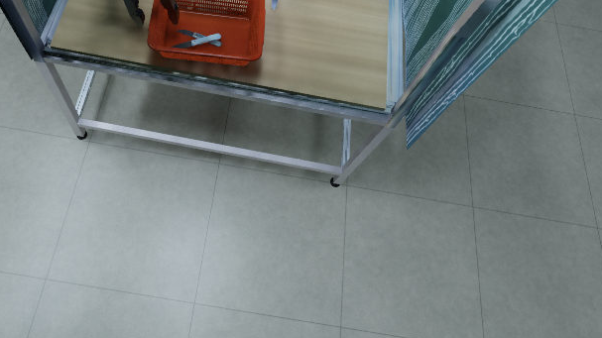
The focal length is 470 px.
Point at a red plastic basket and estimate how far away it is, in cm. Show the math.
Pixel: (243, 30)
Edges: (150, 17), (264, 30)
Size in pixels = sqrt((264 - 150)^2 + (30 - 17)^2) = 115 px
Real size ≈ 35.7 cm
Depth = focal length * real size / size in pixels = 470 * 35.7 / 115 = 145.9 cm
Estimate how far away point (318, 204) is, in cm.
213.7
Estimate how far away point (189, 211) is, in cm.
206.6
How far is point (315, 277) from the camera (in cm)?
199.5
